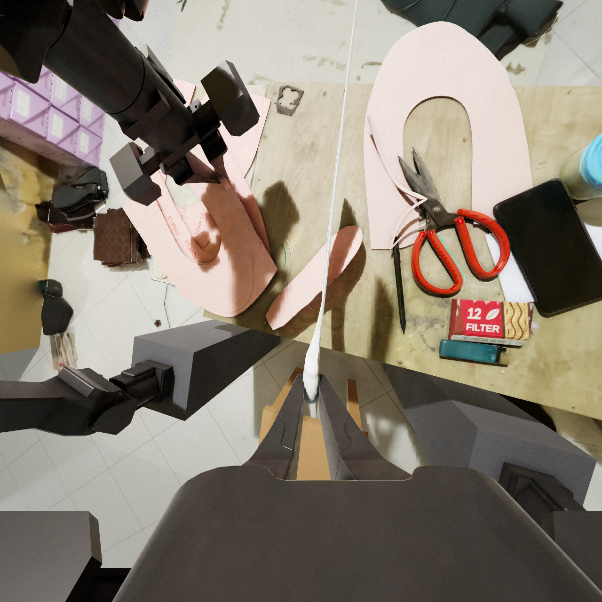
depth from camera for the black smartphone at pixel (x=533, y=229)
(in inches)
10.6 inches
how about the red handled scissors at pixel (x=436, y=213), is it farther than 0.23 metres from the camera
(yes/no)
yes
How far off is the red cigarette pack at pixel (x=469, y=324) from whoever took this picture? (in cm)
28.2 centimetres
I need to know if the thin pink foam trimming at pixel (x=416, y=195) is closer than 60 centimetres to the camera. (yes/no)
yes
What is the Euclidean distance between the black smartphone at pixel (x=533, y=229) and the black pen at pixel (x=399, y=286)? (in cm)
17.6 centimetres
